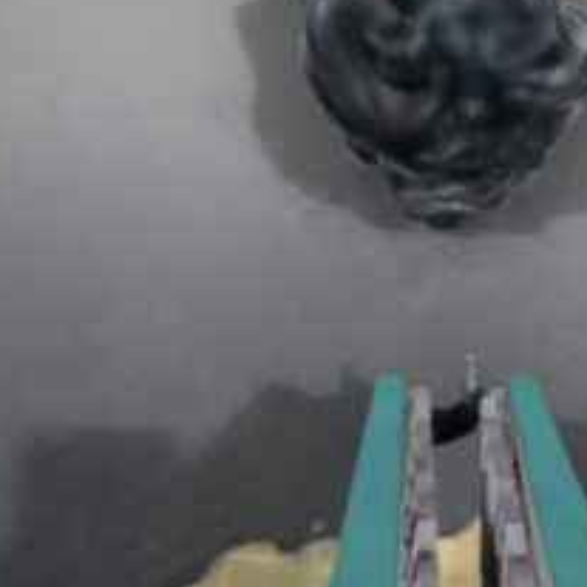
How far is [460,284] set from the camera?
0.143 meters

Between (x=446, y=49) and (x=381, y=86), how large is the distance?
1.3cm

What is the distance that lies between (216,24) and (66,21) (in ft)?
0.120

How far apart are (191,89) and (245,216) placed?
0.032 meters

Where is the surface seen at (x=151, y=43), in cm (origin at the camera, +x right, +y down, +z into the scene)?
(-3.2, -5.9, 15.8)

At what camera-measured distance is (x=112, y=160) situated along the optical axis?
0.163 metres

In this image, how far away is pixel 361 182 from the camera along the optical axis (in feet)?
0.483

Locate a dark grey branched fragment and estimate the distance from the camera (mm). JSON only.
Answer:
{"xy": [472, 387], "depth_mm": 96}

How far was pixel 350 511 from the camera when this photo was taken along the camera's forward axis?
0.071m

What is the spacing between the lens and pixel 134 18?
0.158 meters

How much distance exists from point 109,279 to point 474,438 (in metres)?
0.092

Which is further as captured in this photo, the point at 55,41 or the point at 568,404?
the point at 55,41

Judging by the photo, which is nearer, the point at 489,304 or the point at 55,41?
the point at 489,304

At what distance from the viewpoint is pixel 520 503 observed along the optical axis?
2.70 inches

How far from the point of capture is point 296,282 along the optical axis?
15.3cm

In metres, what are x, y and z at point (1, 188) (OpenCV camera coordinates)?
(-0.067, -0.026, 0.171)

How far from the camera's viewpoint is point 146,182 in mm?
161
